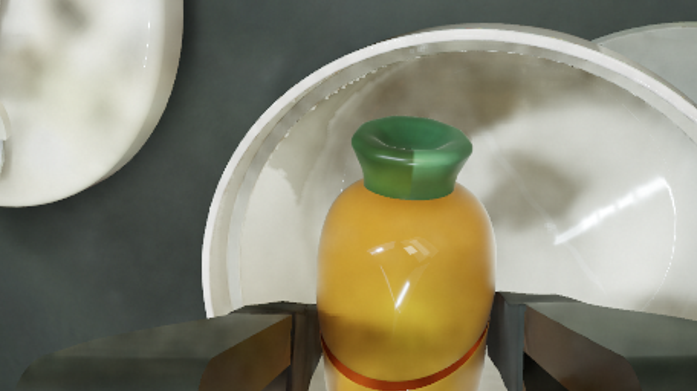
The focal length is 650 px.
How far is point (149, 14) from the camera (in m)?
0.17
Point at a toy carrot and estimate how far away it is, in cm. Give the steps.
Location: (419, 229)
Edge pixels: (406, 116), (406, 380)
Size in the image = 380 − 116 = 264 px
Physical size ≈ 5.0 cm
Depth = focal length × physical size ÷ size in the image = 650 × 5.0 ÷ 264 = 12.3 cm
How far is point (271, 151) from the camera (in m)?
0.13
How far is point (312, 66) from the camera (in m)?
0.18
